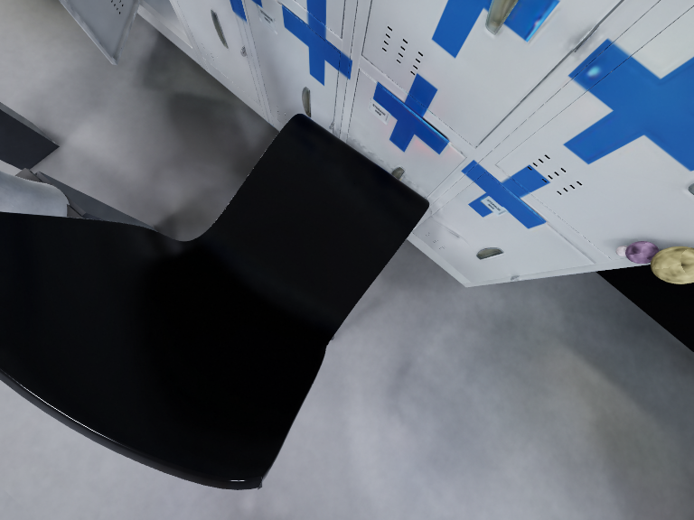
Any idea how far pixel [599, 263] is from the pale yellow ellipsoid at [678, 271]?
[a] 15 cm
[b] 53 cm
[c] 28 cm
[a]
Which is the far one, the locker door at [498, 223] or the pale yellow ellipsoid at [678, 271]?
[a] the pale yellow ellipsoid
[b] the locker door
[b]
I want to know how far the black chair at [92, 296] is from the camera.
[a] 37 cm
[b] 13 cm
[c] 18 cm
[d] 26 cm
[d]
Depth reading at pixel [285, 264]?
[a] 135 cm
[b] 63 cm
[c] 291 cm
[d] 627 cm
[b]
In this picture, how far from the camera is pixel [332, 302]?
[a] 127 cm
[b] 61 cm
[b]
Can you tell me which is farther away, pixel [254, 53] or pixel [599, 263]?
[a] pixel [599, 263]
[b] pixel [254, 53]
[b]
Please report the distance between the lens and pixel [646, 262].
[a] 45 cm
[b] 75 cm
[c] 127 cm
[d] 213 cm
[a]
